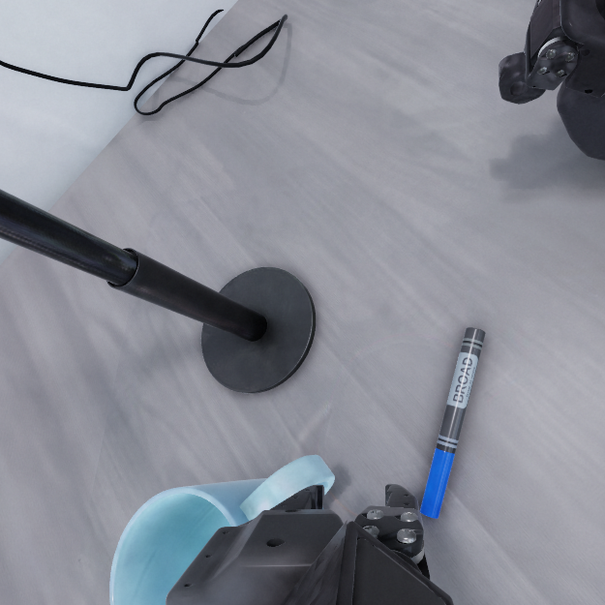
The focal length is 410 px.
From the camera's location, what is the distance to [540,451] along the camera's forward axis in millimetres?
245

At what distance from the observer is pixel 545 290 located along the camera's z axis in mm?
276

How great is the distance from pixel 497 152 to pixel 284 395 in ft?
0.906

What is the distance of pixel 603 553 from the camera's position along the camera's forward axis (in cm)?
21.1

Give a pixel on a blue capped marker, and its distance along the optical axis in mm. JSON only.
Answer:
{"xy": [469, 360], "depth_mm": 274}

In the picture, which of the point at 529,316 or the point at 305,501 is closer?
the point at 305,501

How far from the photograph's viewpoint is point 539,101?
0.326 metres

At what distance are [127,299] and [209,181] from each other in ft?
0.521

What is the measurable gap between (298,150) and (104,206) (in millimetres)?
270

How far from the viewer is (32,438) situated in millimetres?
491

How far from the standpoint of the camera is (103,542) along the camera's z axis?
1.313 feet

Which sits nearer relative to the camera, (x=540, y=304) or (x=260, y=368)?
(x=540, y=304)

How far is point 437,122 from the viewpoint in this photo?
369mm

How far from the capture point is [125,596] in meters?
0.244

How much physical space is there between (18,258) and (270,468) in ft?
1.552

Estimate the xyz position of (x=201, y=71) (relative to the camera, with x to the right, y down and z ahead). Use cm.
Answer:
(-11.4, -28.2, 55.7)

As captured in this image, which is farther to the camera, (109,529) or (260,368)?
(109,529)

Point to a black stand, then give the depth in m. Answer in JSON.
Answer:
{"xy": [237, 331], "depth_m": 0.355}

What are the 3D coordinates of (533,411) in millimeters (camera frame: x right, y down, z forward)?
(163, 77, 255)
